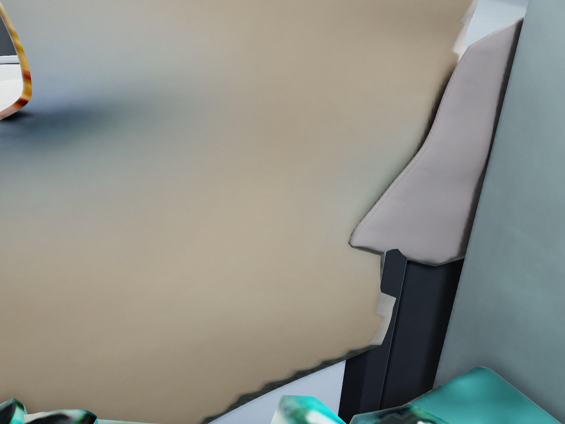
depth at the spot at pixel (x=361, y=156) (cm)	25.8
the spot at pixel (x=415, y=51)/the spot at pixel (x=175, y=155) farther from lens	spot at pixel (x=415, y=51)
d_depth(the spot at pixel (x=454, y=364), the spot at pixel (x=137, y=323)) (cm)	12.3
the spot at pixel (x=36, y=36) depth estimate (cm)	15.3
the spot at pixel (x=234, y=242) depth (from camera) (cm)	23.8
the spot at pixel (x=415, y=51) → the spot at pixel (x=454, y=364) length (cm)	18.1
